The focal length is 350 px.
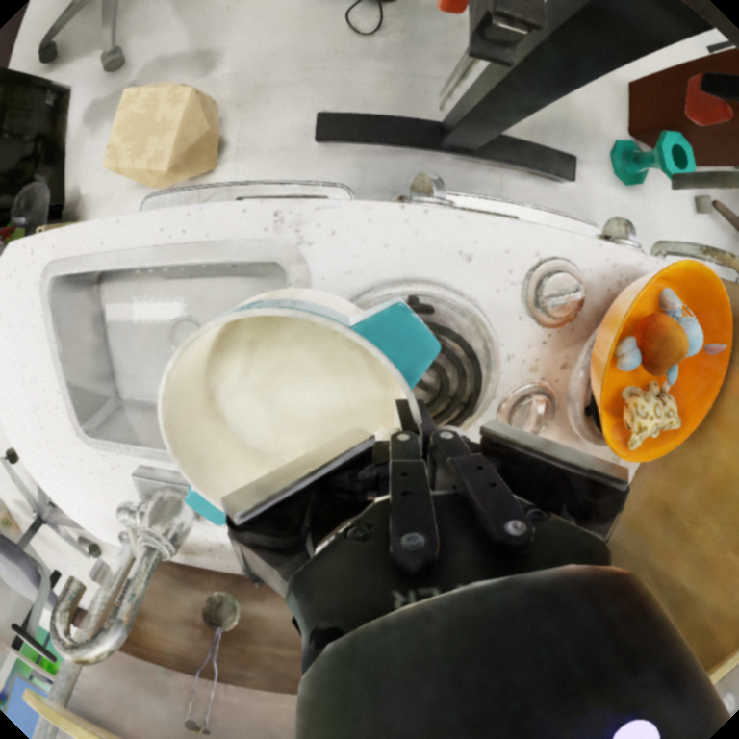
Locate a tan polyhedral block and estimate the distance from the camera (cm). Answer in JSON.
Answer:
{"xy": [160, 119], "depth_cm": 45.0}

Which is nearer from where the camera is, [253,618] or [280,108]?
[253,618]

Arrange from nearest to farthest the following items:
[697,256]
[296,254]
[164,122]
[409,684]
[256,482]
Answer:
1. [409,684]
2. [256,482]
3. [296,254]
4. [697,256]
5. [164,122]

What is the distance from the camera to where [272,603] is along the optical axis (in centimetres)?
31.1

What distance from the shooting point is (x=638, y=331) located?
0.197 m

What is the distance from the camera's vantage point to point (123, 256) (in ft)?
0.651

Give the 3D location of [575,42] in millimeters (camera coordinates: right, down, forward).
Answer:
(174, -276, 160)

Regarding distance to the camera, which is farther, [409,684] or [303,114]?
[303,114]

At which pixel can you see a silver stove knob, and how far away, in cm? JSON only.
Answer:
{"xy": [565, 300], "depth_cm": 20.3}

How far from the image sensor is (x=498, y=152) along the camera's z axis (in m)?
0.597

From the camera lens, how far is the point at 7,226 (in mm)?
443

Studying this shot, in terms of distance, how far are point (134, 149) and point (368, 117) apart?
1.551 feet

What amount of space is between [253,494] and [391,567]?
0.042 meters

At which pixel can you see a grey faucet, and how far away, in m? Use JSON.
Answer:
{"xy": [108, 647], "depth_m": 0.129}

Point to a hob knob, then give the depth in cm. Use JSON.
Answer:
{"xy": [532, 409], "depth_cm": 24.2}

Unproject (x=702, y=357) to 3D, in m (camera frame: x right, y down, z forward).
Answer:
(0.294, -0.011, 0.204)

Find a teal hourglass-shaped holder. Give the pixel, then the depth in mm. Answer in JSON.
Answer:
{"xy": [670, 145], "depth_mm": 446}

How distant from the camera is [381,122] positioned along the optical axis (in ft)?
1.888

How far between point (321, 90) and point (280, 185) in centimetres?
52.4

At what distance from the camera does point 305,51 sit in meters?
0.544

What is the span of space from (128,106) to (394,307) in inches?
30.03

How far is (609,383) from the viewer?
0.229 m
